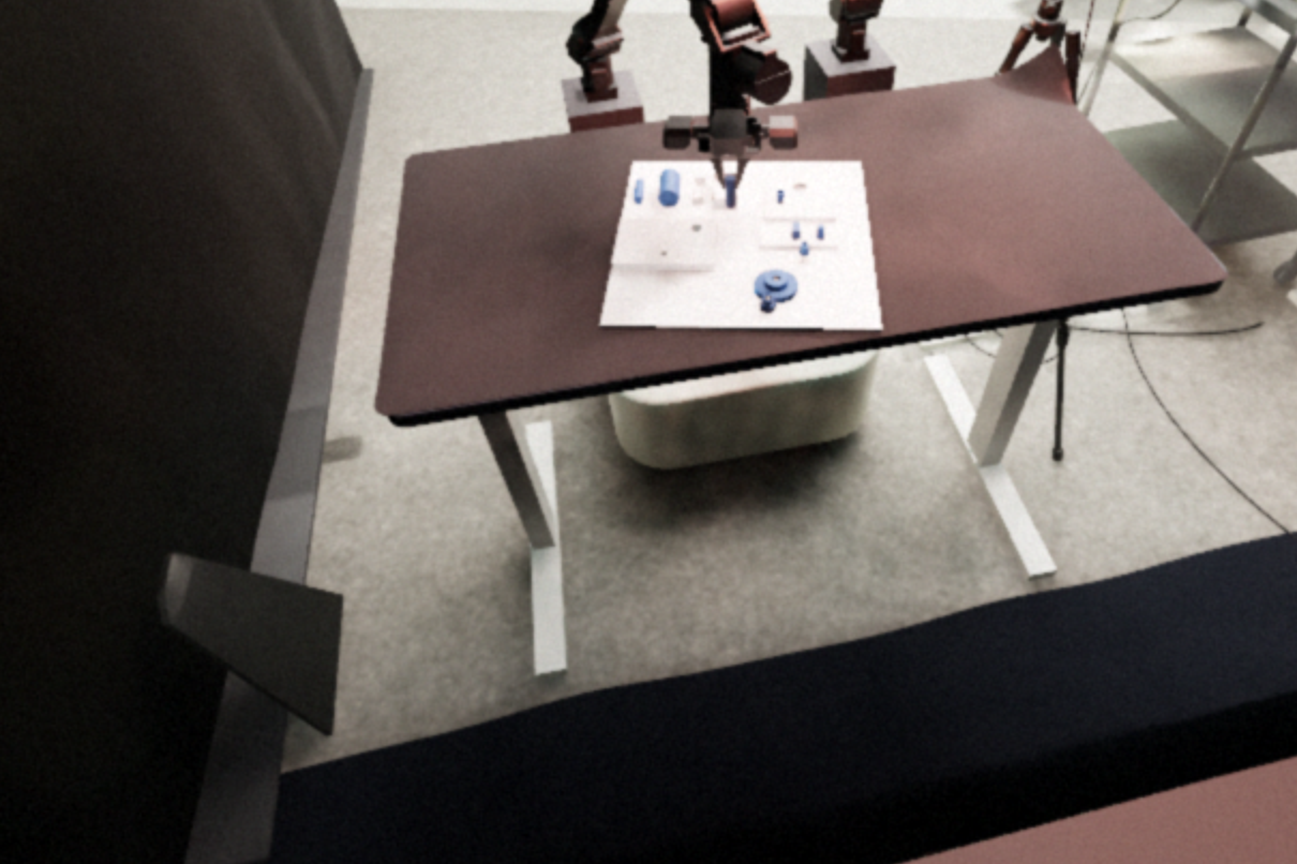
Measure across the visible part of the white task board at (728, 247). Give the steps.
Real span ~ 38.1 cm
Opposite edges: (615, 247), (871, 247)
Span in pixels = 871 - 615 = 256 px
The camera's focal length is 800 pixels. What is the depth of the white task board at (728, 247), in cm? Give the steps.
Distance from the camera = focal length * real span / span in pixels = 800 * 38.1 / 256 = 119.1 cm
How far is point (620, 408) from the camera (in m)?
1.79
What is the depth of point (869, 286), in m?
1.13
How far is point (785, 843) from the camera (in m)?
1.41
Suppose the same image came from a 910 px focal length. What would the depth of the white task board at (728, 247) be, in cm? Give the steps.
Distance from the camera = focal length * real span / span in pixels = 910 * 38.1 / 256 = 135.4 cm
